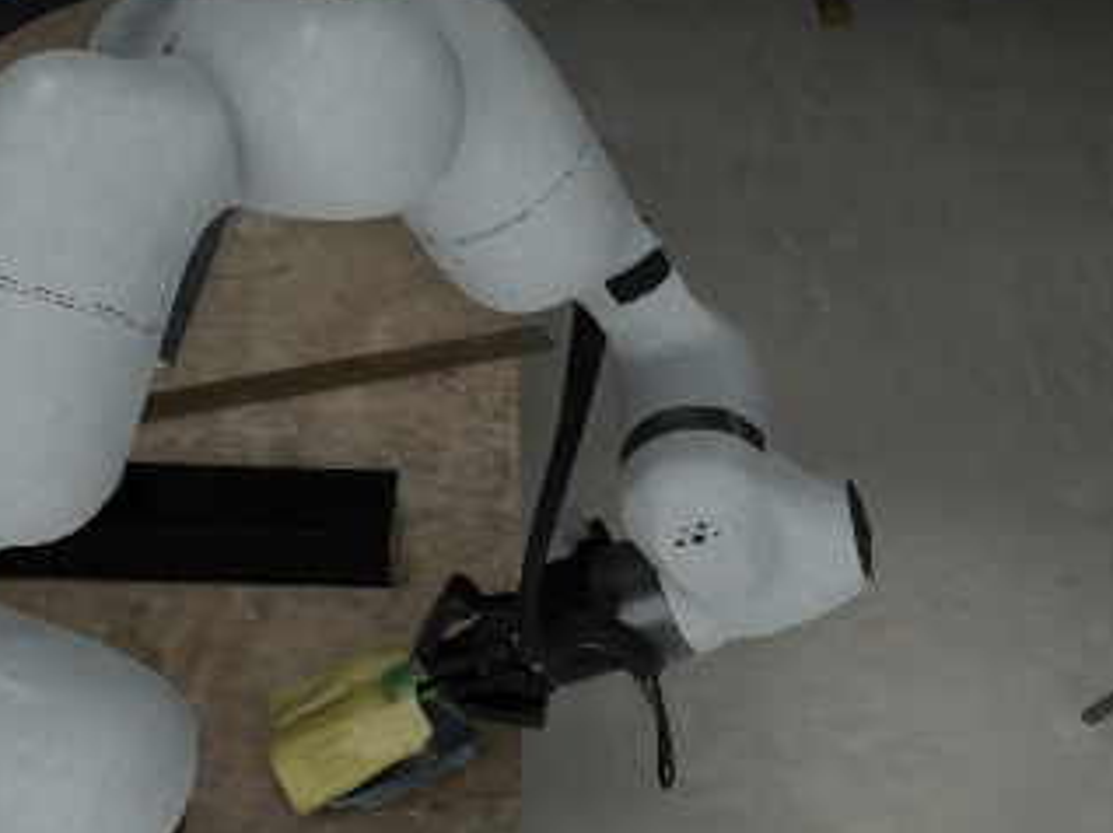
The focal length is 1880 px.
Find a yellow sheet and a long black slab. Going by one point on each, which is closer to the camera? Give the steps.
Yellow sheet: at (344, 736), depth ≈ 129.6 cm
Long black slab: at (222, 512), depth ≈ 146.0 cm
Depths: 129.6 < 146.0
Closer: yellow sheet
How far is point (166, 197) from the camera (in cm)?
80.9
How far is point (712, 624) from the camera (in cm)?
120.7
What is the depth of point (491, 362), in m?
1.767
